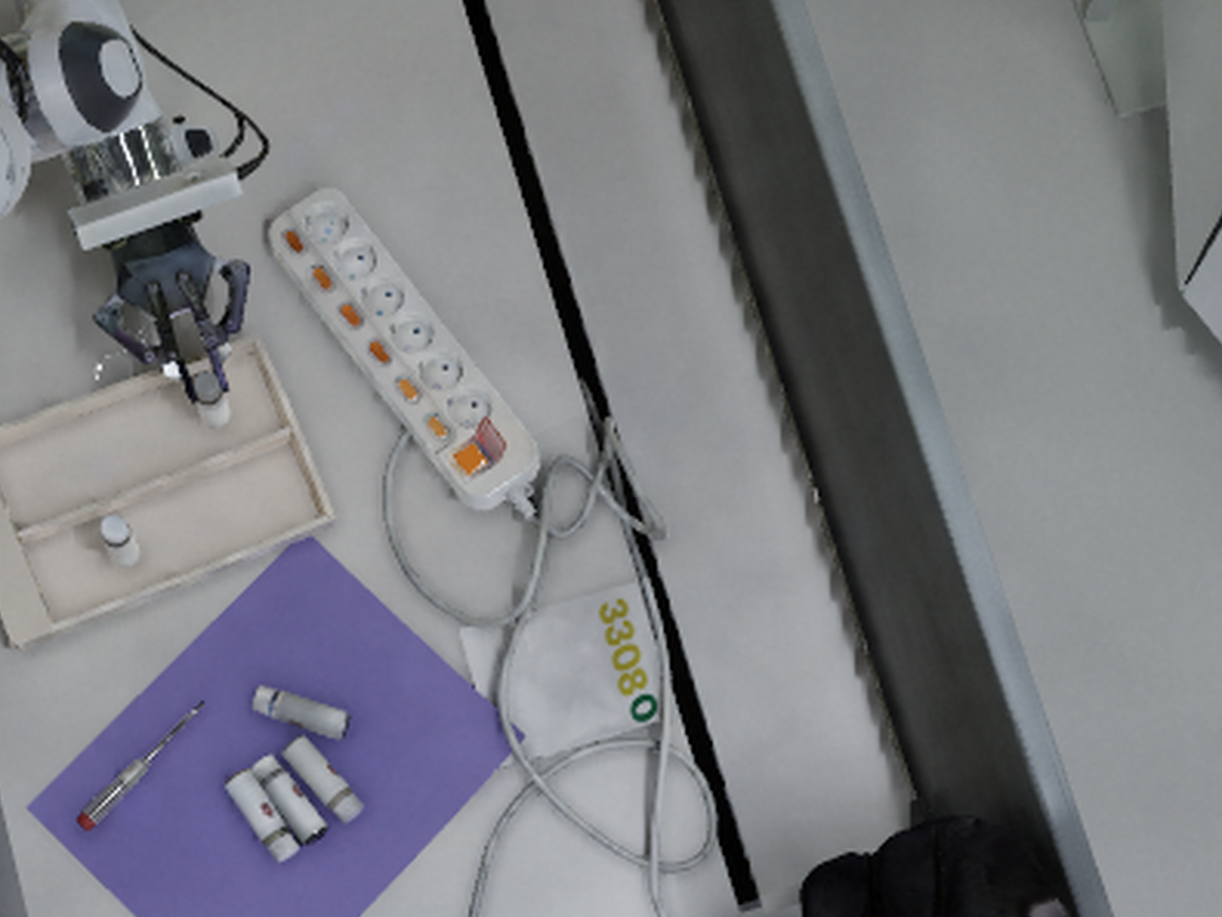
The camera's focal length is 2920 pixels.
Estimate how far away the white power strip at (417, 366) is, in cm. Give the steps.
Real span ~ 33.7 cm
Edges: (294, 207), (533, 515)
Apparent span = sqrt((533 - 294)**2 + (515 - 207)**2) = 390 px
Distance from the camera = focal length * real span / apparent span = 2920 * 33.7 / 390 = 252.3 cm
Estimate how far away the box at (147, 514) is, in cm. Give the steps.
Real span ~ 18.4 cm
Edges: (98, 391), (177, 589)
Apparent span = sqrt((177 - 98)**2 + (589 - 391)**2) = 213 px
Distance from the camera = focal length * real span / apparent span = 2920 * 18.4 / 213 = 252.2 cm
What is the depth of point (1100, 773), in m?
2.415
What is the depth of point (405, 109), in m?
2.552
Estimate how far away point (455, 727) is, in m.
2.388
